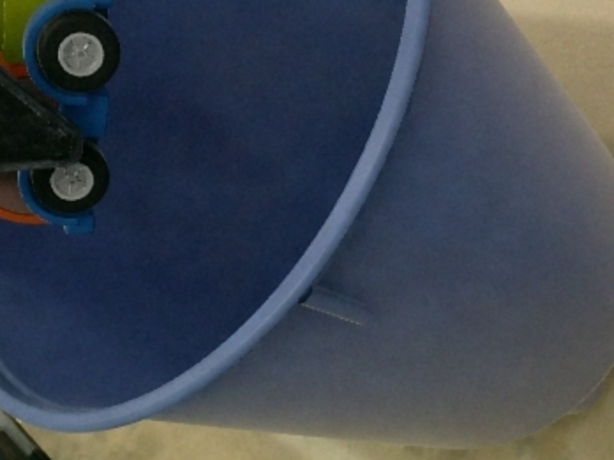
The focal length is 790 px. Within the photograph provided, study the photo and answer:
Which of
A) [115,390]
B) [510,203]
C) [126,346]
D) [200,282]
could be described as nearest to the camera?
[510,203]

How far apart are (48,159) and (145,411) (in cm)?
10.0

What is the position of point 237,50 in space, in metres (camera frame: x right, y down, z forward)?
(-0.038, -0.098, 0.428)

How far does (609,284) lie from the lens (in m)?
0.36

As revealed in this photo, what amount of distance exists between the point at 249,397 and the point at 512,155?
11.5 centimetres

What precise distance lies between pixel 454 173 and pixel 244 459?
1.208 feet

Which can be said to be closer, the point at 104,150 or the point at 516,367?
the point at 516,367

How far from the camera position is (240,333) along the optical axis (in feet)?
0.68

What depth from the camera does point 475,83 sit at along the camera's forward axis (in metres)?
0.24

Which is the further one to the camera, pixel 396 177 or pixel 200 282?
pixel 200 282

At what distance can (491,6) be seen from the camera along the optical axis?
0.891ft

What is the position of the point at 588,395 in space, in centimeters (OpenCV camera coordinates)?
(13.7, 8.1, 40.8)

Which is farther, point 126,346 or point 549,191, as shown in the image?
point 126,346

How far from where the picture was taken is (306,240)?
20.40 inches

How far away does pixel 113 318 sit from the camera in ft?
1.23

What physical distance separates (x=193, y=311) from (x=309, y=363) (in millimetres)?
194

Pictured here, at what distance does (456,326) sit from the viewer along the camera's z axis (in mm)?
277

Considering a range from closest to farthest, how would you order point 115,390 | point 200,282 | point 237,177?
point 115,390 < point 200,282 < point 237,177

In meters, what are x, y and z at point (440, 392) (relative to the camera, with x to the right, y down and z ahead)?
(0.049, 0.061, 0.307)

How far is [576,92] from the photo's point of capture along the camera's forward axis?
0.48 meters

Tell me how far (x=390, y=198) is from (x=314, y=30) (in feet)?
0.77

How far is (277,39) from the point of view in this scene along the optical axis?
43.1 centimetres

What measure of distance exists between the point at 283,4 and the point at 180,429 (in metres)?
0.34
